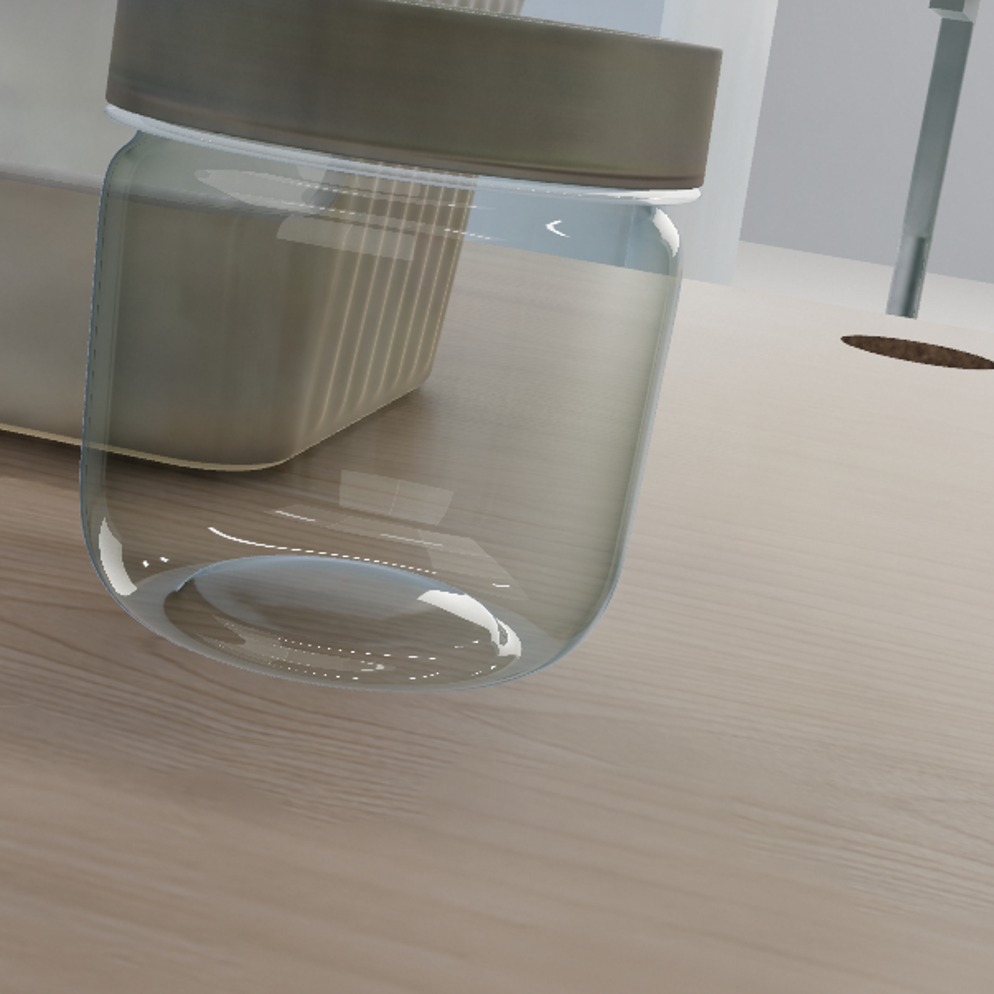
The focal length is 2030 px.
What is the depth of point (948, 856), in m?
0.236
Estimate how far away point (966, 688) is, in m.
0.300
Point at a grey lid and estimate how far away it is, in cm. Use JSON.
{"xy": [231, 60], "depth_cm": 23.6}
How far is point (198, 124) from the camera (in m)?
0.240
